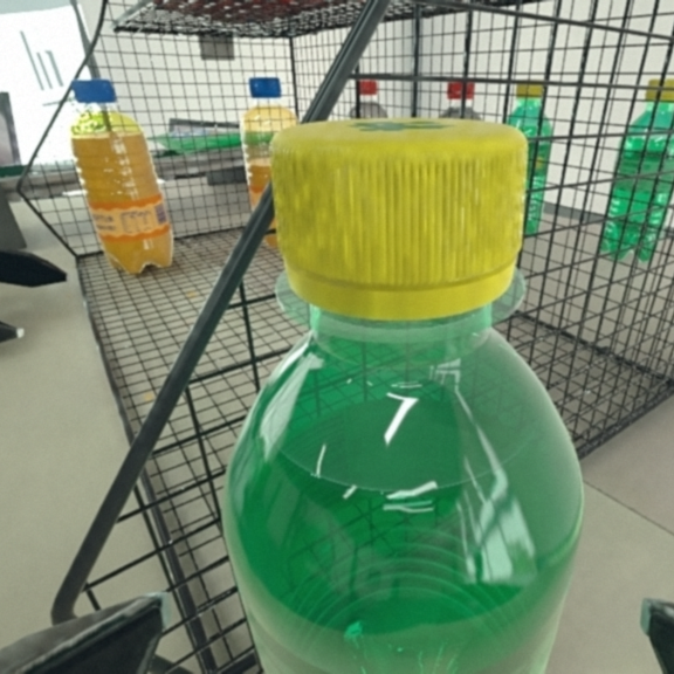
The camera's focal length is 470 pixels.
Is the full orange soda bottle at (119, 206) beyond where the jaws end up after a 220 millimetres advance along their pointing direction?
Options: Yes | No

Yes

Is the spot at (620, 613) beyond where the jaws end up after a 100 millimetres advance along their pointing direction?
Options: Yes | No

No

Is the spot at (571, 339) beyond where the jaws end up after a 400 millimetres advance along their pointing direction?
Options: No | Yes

No

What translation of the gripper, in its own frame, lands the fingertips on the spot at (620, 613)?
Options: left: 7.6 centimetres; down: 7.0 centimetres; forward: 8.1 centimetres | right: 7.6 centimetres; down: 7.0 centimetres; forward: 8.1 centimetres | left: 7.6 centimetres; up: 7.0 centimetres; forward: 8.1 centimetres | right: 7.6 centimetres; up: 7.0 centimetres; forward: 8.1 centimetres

right: 7.6 centimetres; down: 7.0 centimetres; forward: 8.1 centimetres

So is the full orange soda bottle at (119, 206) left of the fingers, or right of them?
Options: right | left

left

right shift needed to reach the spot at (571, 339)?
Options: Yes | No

Yes

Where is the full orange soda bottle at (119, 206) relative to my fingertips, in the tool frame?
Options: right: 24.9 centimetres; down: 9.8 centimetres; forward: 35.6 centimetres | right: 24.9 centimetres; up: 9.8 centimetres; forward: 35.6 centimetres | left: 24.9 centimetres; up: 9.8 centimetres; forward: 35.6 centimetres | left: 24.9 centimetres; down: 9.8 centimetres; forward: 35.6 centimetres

left: 24.9 centimetres; up: 9.8 centimetres; forward: 35.6 centimetres

